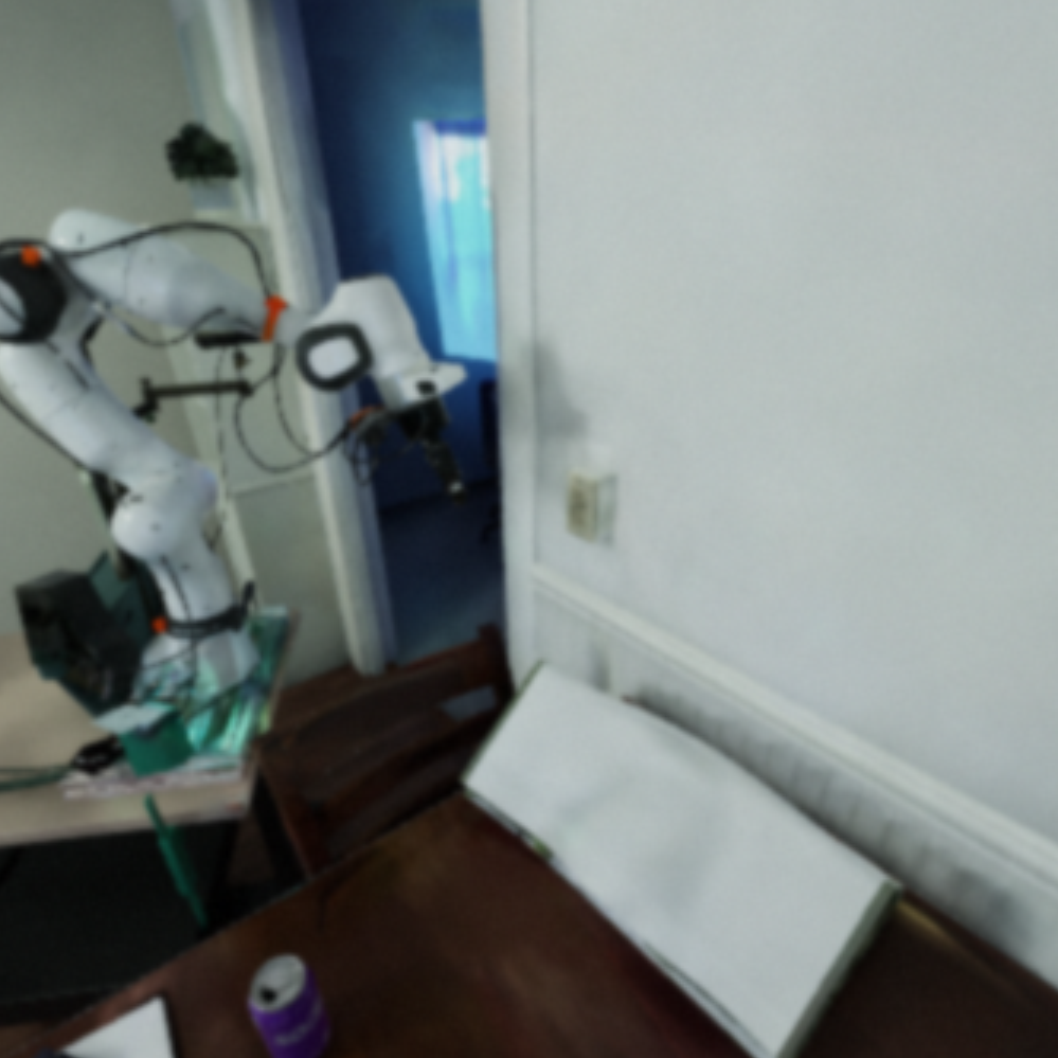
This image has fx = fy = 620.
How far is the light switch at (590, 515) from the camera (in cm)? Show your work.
Physical size ≈ 12.7 cm
Edge pixels: (590, 467), (590, 543)
Size in pixels = 543 - 467 = 76 px
Distance from the camera = focal length * physical size / size in pixels = 620 * 12.7 / 76 = 103.6 cm
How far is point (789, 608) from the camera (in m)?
0.85
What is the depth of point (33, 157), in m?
1.82
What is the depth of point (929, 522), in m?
0.68
